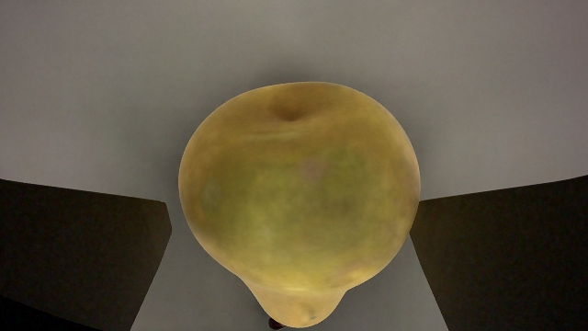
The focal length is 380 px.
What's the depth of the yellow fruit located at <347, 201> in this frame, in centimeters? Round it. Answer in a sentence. In this image, the depth of the yellow fruit located at <347, 201> is roughly 9 centimeters.
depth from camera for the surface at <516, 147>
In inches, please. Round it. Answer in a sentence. The distance from the camera to the surface at <516, 147> is 6 inches.
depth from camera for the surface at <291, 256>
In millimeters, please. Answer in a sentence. From the viewpoint of this photo, the surface at <291, 256> is 92 millimeters away.
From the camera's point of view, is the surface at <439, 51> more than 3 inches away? Yes
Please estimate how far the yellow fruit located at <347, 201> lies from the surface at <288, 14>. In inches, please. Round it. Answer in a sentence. Measured point to point, the yellow fruit located at <347, 201> and the surface at <288, 14> are 4 inches apart.
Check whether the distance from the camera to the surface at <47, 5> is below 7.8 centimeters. No
